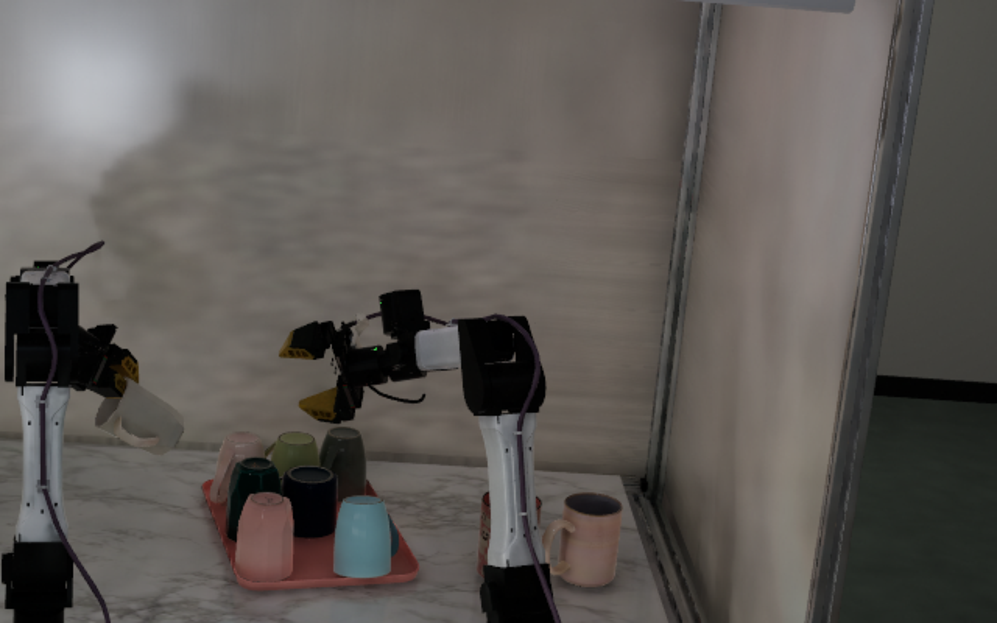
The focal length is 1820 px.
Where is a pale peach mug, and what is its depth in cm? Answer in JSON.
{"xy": [600, 511], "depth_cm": 270.4}
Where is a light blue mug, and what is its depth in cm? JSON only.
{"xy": [363, 536], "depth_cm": 257.9}
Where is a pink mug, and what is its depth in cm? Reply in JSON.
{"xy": [256, 542], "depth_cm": 256.1}
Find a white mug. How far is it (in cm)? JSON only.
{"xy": [140, 419], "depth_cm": 262.5}
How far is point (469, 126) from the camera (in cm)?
294.3
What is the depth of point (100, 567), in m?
2.588
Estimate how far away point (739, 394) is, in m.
2.621
